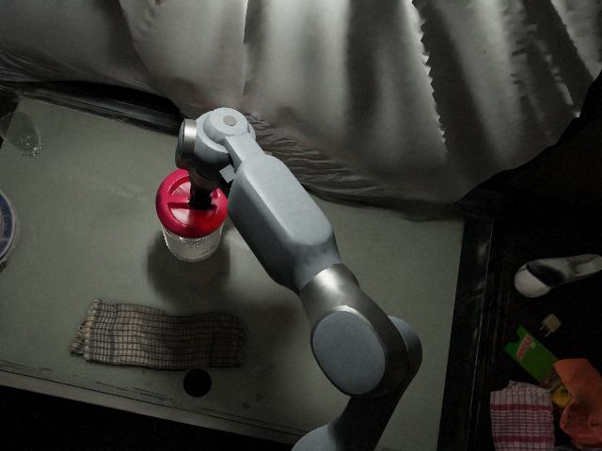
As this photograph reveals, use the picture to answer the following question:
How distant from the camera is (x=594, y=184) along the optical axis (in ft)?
4.773

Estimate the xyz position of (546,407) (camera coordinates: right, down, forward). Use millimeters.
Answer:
(533, 394, 1297)

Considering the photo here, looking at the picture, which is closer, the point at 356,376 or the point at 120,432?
the point at 356,376

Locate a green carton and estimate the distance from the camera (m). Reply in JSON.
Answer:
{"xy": [536, 358], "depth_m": 1.365}

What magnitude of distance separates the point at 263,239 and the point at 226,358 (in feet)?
2.036

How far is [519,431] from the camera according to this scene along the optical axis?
4.231ft

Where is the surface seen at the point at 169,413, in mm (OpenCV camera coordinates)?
(-276, 396, 1258)

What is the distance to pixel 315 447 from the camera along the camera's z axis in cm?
69.7

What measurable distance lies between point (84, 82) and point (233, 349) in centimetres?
74.8

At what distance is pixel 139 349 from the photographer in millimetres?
1275

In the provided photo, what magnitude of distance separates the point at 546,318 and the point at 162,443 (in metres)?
1.091

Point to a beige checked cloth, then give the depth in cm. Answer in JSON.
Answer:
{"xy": [208, 344], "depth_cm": 130.1}

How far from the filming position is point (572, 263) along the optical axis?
1.434 metres

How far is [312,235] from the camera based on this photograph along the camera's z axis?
28.51 inches

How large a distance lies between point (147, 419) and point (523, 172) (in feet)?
4.040

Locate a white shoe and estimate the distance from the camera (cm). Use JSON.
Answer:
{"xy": [537, 281], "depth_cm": 138.2}

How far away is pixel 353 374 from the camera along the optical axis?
648 mm

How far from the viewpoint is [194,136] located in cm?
80.2

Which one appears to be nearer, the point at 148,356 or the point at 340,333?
the point at 340,333

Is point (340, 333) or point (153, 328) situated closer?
point (340, 333)

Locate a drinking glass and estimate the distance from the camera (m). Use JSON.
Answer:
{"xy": [23, 139], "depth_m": 1.343}
